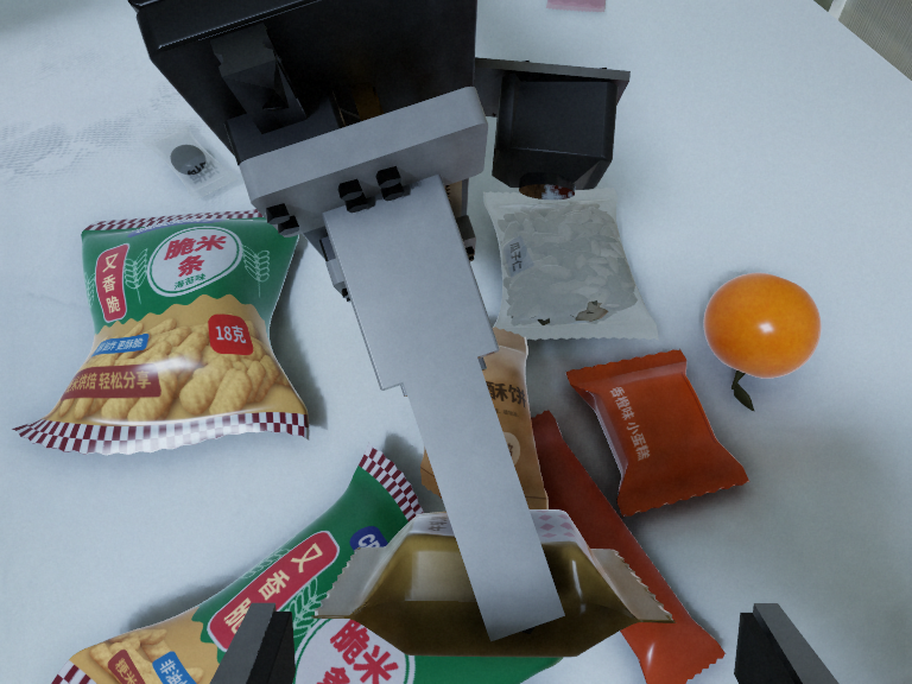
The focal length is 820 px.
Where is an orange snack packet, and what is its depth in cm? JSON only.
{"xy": [654, 404], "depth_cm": 32.4}
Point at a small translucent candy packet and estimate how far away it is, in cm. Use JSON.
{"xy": [198, 176], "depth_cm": 41.3}
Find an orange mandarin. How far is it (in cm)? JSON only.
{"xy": [743, 329], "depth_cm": 32.6}
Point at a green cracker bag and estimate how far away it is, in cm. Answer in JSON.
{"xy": [184, 325], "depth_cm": 32.0}
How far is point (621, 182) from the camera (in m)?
0.425
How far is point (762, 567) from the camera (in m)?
0.309
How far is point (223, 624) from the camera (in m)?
0.254
